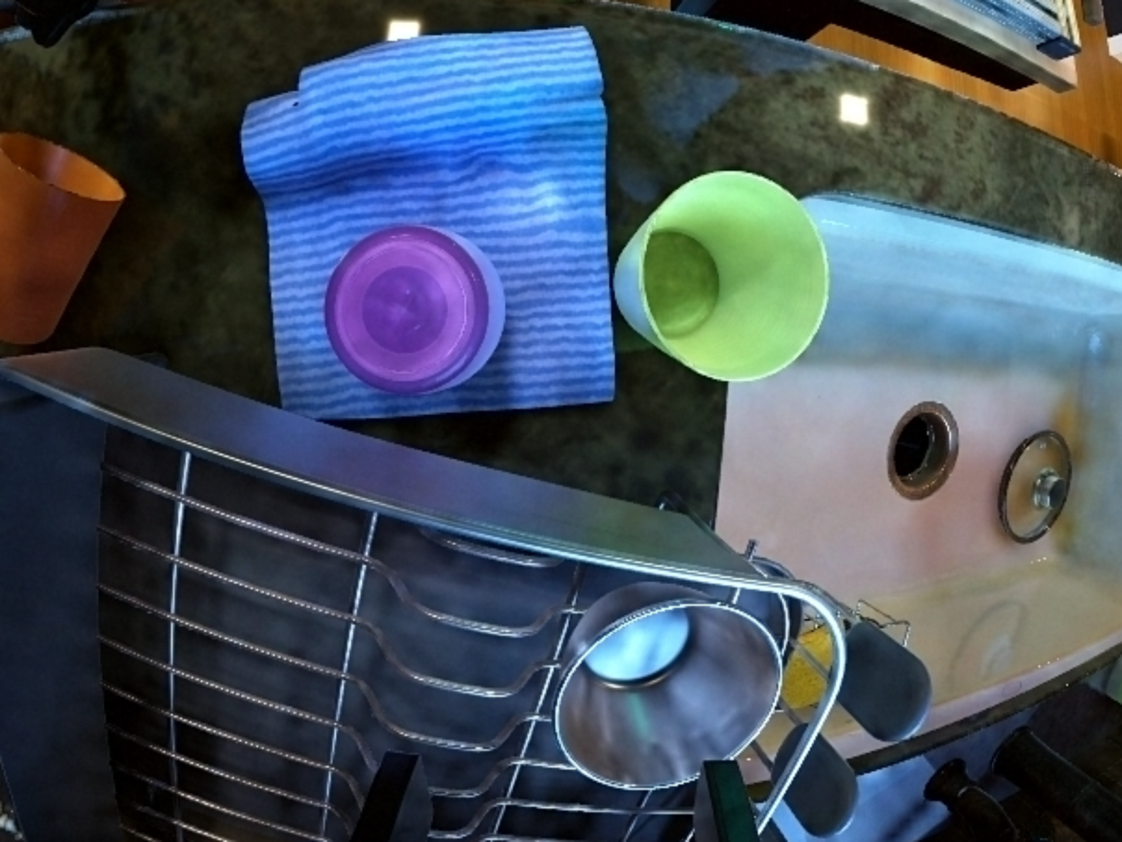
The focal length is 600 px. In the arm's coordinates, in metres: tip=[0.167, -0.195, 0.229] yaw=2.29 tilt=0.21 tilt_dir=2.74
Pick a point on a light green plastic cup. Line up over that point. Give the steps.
Light green plastic cup: at (747, 244)
Going straight down, the gripper lands at: (505, 516)
Error right in the image ≈ 0.106 m
Error up in the image ≈ 0.128 m
Image right, in the arm's axes = (cos(yaw), sin(yaw)) = (cos(2.29), sin(2.29)) = (-0.659, 0.752)
Image up, in the arm's axes = (-sin(yaw), cos(yaw)) = (-0.752, -0.659)
Move = error right · image right + error up · image up = 0.106 · (-0.659, 0.752) + 0.128 · (-0.752, -0.659) = (-0.166, -0.005) m
New position = tip + move = (0.167, -0.195) + (-0.166, -0.005) = (0.001, -0.200) m
Length of the move = √((-0.166)² + (-0.005)²) = 0.166 m
Already lined up (within 0.02 m)? 0.166 ≥ 0.02, so no
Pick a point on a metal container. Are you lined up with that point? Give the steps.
Metal container: at (641, 692)
Going straight down, the gripper lands at: (505, 516)
Error right in the image ≈ 0.055 m
Error up in the image ≈ -0.074 m
Image right, in the arm's axes = (cos(yaw), sin(yaw)) = (cos(2.29), sin(2.29)) = (-0.659, 0.752)
Image up, in the arm's axes = (-sin(yaw), cos(yaw)) = (-0.752, -0.659)
Move = error right · image right + error up · image up = 0.055 · (-0.659, 0.752) + (-0.074) · (-0.752, -0.659) = (0.019, 0.090) m
New position = tip + move = (0.167, -0.195) + (0.019, 0.090) = (0.186, -0.105) m
Length of the move = √(0.019² + 0.090²) = 0.092 m
Lined up (within 0.02 m)? 0.092 ≥ 0.02, so no
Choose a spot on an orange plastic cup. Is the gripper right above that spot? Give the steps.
Orange plastic cup: at (15, 290)
Going straight down, the gripper lands at: (505, 516)
Error right in the image ≈ -0.226 m
Error up in the image ≈ 0.112 m
Image right, in the arm's axes = (cos(yaw), sin(yaw)) = (cos(2.29), sin(2.29)) = (-0.659, 0.752)
Image up, in the arm's axes = (-sin(yaw), cos(yaw)) = (-0.752, -0.659)
Move = error right · image right + error up · image up = -0.226 · (-0.659, 0.752) + 0.112 · (-0.752, -0.659) = (0.065, -0.244) m
New position = tip + move = (0.167, -0.195) + (0.065, -0.244) = (0.232, -0.439) m
Length of the move = √(0.065² + (-0.244)²) = 0.253 m
Lined up (within 0.02 m)? 0.253 ≥ 0.02, so no
